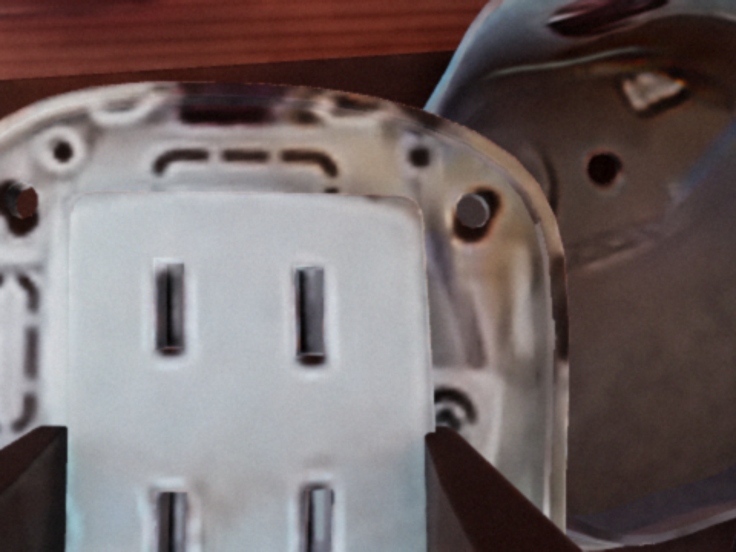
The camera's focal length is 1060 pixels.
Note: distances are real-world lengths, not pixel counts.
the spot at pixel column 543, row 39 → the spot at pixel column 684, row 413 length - 7 centimetres.
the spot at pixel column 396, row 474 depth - 10 centimetres.
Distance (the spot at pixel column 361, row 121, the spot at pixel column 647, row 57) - 11 centimetres.
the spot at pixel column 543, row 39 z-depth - 19 centimetres.
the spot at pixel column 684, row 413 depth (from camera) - 20 centimetres.
